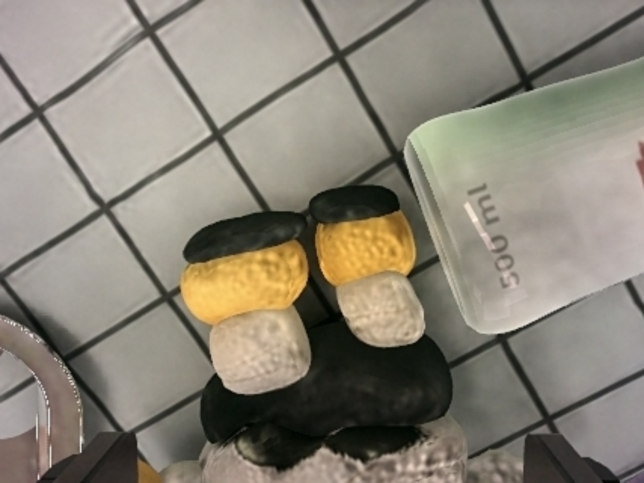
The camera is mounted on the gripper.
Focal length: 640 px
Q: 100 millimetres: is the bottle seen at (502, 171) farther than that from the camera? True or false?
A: True
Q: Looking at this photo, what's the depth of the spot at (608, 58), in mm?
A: 196 millimetres
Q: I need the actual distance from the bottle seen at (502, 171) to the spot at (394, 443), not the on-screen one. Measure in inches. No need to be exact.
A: 3 inches
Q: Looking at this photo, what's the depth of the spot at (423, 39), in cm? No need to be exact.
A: 20 centimetres
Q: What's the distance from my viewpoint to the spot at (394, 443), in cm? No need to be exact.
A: 17 centimetres
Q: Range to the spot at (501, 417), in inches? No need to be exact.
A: 9 inches
